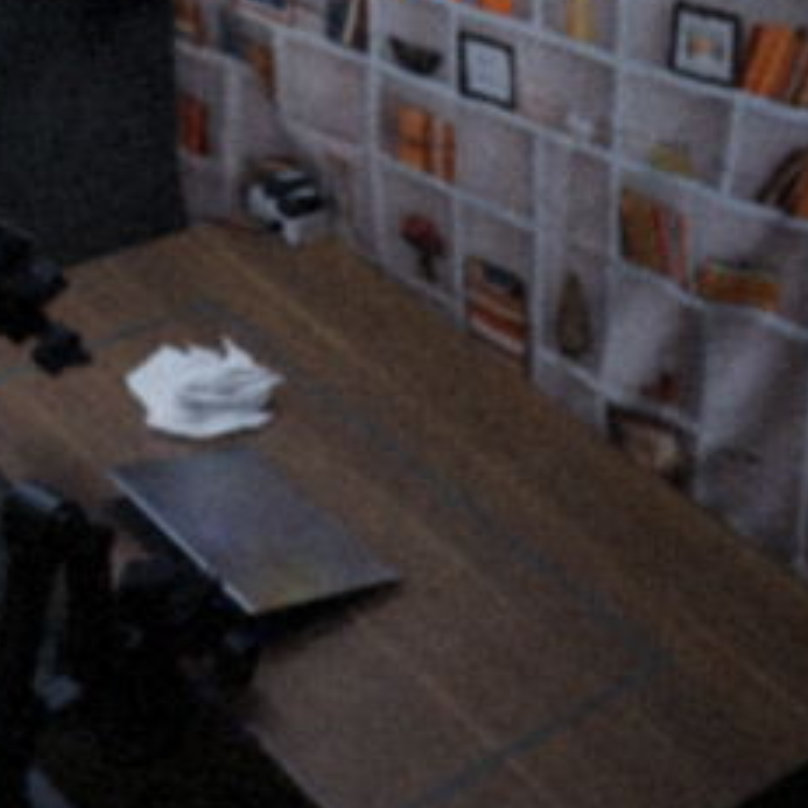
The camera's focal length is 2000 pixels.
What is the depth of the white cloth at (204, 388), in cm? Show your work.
True size: about 20.7 cm
Opposite edges: (140, 400), (279, 374)
Size in the image = sqrt((279 - 140)^2 + (400 - 374)^2) = 141 px
Distance from the camera = focal length * true size / size in the image = 2000 * 20.7 / 141 = 293.6 cm
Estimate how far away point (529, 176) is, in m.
2.88
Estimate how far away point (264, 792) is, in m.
3.46
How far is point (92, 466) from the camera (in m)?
2.79
